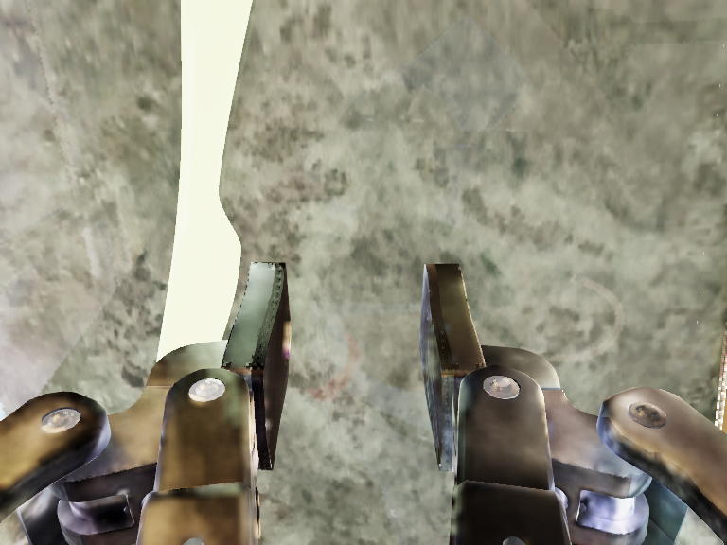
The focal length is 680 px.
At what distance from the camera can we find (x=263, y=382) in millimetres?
106

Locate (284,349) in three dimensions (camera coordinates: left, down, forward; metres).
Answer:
(0.015, 0.014, 0.128)

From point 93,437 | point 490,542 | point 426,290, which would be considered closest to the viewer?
point 490,542

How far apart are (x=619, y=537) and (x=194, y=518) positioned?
0.197ft

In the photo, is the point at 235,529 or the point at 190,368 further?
the point at 190,368

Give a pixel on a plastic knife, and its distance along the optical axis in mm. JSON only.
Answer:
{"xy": [201, 22], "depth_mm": 177}

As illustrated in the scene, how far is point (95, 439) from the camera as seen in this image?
9.1 cm

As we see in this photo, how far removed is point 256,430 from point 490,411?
0.040 meters

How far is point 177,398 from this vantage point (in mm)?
96

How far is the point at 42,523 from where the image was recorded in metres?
0.102

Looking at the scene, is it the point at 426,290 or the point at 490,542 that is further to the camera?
the point at 426,290

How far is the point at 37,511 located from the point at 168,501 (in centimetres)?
3.8

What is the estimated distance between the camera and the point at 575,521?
0.098 m

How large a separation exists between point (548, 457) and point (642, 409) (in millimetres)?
16

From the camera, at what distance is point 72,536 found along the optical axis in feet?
0.318

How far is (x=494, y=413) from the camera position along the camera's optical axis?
0.093m

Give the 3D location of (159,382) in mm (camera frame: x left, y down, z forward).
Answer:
(32, 17, 107)

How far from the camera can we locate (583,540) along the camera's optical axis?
9.9 cm
